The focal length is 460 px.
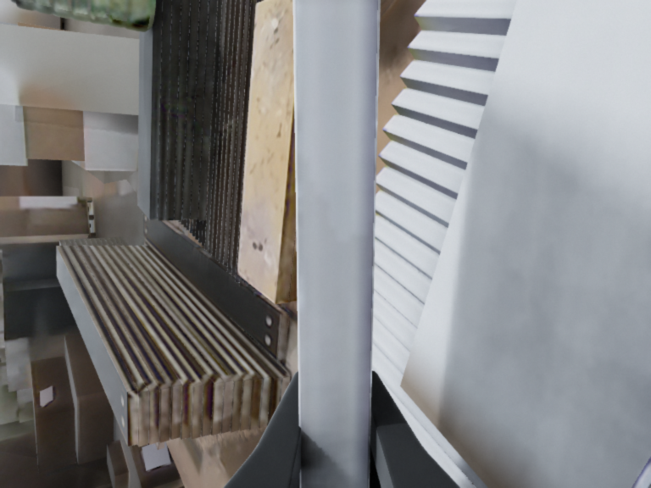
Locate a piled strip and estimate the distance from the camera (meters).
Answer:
[114, 380], 0.623 meters

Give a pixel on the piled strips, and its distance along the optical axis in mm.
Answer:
(155,370), 621 mm

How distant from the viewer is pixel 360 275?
84mm

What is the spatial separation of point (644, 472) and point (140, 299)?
800 mm

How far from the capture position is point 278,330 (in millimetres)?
643

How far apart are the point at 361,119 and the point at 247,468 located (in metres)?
0.06

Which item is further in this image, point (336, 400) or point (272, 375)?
point (272, 375)

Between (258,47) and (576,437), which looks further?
(258,47)

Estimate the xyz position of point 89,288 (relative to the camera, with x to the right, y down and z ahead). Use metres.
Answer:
(-0.433, 0.082, 0.847)

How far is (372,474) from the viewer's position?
0.10 m

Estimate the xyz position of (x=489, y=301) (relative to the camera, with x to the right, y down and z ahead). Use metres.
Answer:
(0.075, 0.026, 0.210)

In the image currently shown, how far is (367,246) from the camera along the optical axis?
0.08m

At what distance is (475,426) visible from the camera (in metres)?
0.22

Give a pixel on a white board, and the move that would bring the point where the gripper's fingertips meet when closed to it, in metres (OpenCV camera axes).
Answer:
(333, 216), offset (-0.001, -0.043, -0.039)

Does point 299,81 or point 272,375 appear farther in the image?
point 272,375

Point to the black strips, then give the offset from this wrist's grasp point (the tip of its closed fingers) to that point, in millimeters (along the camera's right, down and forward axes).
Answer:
(176,215), offset (-225, -80, 569)

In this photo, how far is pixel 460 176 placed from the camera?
250mm

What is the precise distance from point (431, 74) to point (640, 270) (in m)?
0.16

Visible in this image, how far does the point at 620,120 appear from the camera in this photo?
15.8cm

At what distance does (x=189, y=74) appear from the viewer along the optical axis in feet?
2.09

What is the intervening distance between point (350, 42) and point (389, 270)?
0.23 m
